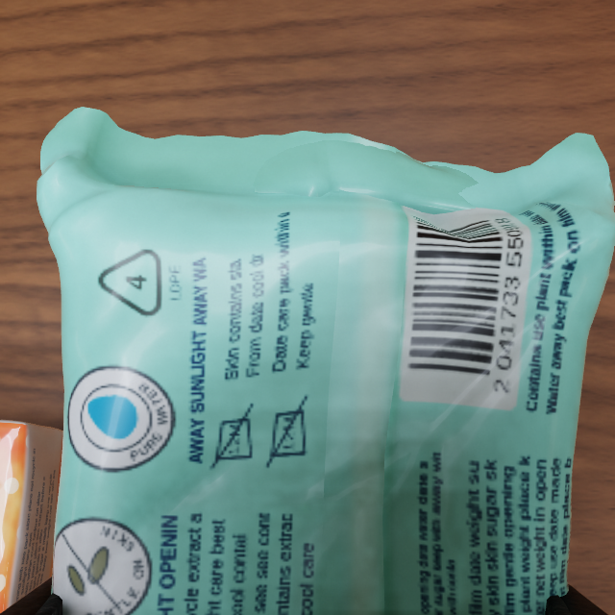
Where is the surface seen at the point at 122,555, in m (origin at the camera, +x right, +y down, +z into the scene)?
(-0.022, 0.029, 0.082)

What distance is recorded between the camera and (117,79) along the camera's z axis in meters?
0.189

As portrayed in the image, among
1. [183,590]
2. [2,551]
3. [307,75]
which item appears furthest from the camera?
[307,75]

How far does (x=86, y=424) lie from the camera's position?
83 millimetres

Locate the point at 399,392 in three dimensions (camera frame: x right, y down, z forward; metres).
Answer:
(0.011, 0.011, 0.088)

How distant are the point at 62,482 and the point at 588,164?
0.082 m

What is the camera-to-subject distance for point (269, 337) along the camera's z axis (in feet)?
0.288

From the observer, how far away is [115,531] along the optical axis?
0.083 m

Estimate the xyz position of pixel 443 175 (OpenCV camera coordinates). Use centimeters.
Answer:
(2.0, -2.0, 10.3)

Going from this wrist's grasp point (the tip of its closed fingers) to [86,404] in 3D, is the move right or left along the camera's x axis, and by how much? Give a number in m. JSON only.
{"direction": "left", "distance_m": 0.027}

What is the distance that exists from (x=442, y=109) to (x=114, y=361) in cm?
13.3

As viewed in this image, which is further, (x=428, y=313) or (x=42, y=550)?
(x=42, y=550)

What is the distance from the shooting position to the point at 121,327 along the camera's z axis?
8.5 cm

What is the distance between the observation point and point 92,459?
8.2cm

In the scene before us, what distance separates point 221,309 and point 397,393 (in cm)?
2.4

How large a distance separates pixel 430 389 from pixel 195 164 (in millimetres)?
47

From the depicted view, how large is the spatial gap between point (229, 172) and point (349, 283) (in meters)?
0.027

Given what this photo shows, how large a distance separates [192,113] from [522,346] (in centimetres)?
12.9

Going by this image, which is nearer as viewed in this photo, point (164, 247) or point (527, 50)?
point (164, 247)

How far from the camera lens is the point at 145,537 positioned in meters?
0.083

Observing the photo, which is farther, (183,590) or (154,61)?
(154,61)

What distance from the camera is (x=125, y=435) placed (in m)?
0.083

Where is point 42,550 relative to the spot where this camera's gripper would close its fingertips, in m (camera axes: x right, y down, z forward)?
(-0.059, 0.012, 0.058)

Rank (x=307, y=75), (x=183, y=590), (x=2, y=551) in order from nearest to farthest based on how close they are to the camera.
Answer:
(x=183, y=590)
(x=2, y=551)
(x=307, y=75)

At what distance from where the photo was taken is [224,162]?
102mm

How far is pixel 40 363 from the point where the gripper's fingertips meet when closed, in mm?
108
